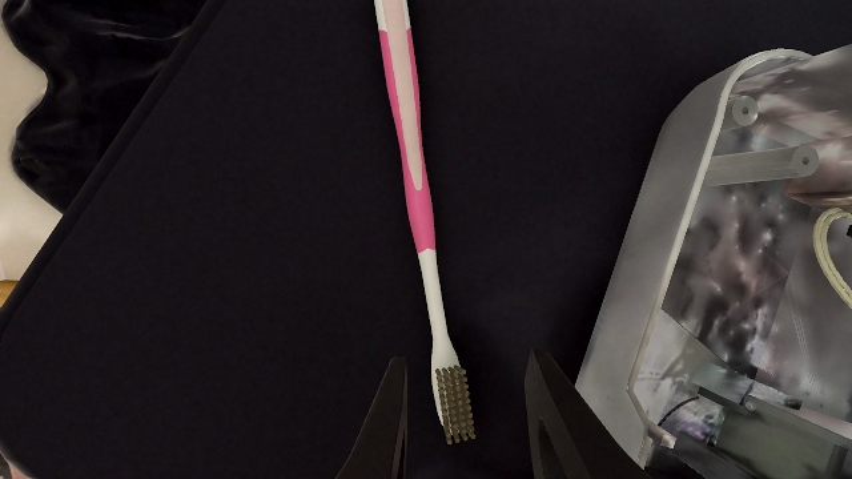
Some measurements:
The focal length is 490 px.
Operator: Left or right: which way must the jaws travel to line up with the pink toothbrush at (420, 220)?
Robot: Left.
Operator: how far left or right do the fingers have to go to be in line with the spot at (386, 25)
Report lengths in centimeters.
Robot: Left by 2.3 cm.
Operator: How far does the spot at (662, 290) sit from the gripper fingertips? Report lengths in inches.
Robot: 2.8 in.
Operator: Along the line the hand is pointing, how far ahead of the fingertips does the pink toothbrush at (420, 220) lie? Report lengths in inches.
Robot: 2.7 in.
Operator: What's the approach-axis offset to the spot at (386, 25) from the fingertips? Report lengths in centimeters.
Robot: 10.2 cm.
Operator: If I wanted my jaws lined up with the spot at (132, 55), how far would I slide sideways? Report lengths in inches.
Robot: Left by 9.2 in.
